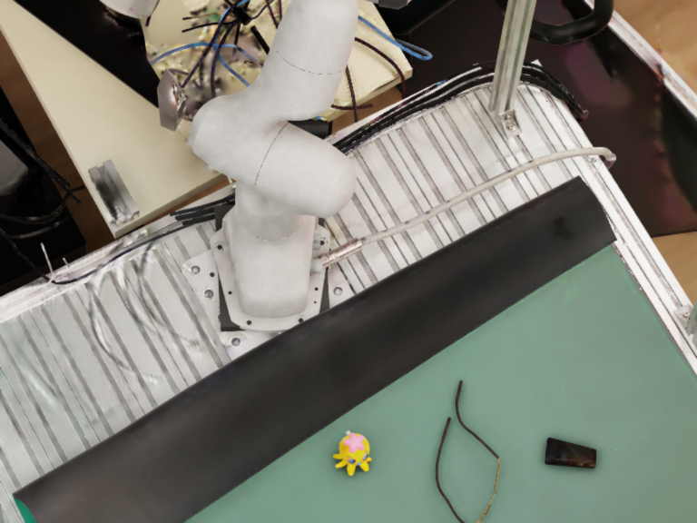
viewer distance to the black rectangular slab @ (556, 458) (metres) = 4.32
Euclidean the point at (395, 125)–the black rectangular slab @ (556, 458) (metres) = 0.61
the point at (590, 431) camera distance (metres) = 4.35
Distance (the point at (304, 57), the point at (636, 399)) (metres) = 0.84
distance camera to the point at (499, 350) (metres) = 4.39
the point at (636, 399) camera distance (metres) = 4.37
the point at (132, 467) depth from viewpoint (metres) = 4.26
spatial distance the point at (674, 13) to the point at (132, 467) (metres) = 1.72
